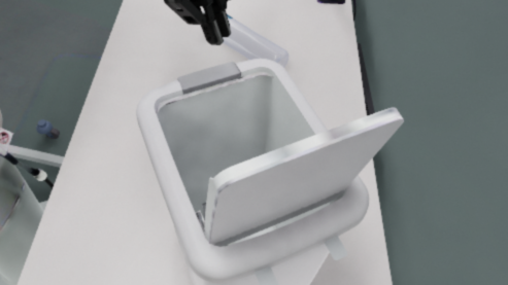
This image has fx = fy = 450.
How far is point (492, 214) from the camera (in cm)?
164.2
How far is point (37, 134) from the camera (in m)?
1.80
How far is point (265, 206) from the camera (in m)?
0.39
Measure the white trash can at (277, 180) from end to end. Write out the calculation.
Actual span ≈ 21.5 cm
Edge pixels: (171, 217), (384, 144)
Apparent span = sqrt((384 - 171)^2 + (217 - 144)^2) = 225 px
